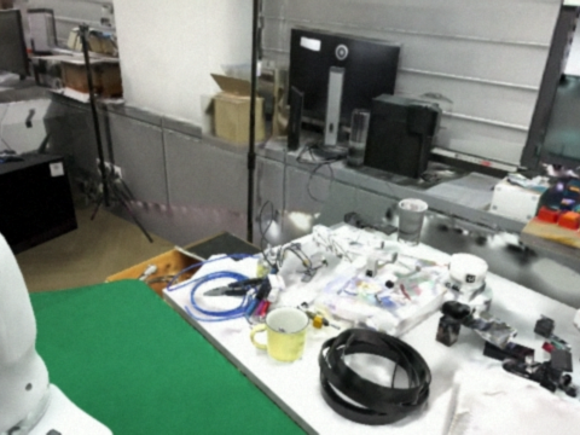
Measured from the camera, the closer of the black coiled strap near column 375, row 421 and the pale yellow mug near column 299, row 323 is the black coiled strap.
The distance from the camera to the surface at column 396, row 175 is 195.6 centimetres.
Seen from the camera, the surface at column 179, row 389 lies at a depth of 93.9 centimetres.
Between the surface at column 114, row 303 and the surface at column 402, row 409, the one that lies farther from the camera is the surface at column 114, row 303.
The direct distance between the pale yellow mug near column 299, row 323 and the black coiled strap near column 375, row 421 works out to 27.8 centimetres.
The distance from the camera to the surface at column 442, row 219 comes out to 178.2 centimetres.
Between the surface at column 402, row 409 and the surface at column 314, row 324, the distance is 30.6 centimetres.
